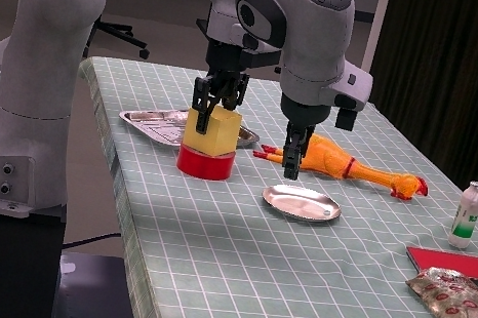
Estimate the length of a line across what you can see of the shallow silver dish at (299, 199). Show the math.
True size ≈ 14.0 cm
Edge pixels: (261, 193), (340, 213)
Size in pixels = √((340 - 261)² + (213 - 193)²) = 81 px
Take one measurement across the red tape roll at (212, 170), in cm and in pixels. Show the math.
True size ≈ 9.9 cm
Edge pixels: (177, 157), (231, 167)
Size in pixels = √((231 - 177)² + (167 - 157)²) = 55 px
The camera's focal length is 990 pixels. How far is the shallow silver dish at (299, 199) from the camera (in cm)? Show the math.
Depth = focal length · true size / size in pixels = 990 · 14.0 / 81 = 171.1 cm
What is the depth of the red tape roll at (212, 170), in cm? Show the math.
Depth = focal length · true size / size in pixels = 990 · 9.9 / 55 = 178.2 cm
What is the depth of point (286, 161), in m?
1.473
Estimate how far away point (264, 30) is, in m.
1.361
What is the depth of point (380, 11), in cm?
278.4
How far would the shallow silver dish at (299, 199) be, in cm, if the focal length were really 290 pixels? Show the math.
Depth = focal length · true size / size in pixels = 290 · 14.0 / 81 = 50.1 cm
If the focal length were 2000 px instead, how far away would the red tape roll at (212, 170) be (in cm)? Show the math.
Depth = focal length · true size / size in pixels = 2000 · 9.9 / 55 = 360.0 cm
